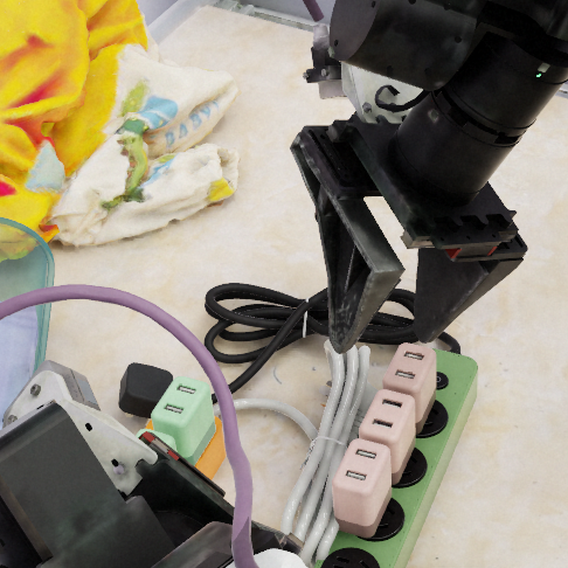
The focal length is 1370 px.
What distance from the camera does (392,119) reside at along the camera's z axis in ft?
2.560

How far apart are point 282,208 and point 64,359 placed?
0.234 meters

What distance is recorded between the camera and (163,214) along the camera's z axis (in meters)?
1.138

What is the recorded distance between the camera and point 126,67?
3.813 ft

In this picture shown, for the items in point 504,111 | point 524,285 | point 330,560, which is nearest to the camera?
point 504,111

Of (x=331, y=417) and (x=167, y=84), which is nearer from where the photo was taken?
(x=331, y=417)

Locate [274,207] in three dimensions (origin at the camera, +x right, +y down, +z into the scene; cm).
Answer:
(-0.8, -6.4, 115.0)

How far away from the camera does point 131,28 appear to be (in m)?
1.197

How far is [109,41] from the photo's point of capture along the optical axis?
3.891ft

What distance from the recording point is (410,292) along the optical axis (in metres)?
1.002

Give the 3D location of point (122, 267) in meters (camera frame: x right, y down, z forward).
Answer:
(-0.131, -0.014, 1.107)

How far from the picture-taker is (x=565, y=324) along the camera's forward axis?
3.357 ft

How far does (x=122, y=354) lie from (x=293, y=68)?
39.8 centimetres

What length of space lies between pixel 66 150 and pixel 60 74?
69 mm

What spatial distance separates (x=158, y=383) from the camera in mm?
956

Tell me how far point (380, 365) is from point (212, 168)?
0.229 metres

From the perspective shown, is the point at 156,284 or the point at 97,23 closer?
the point at 156,284
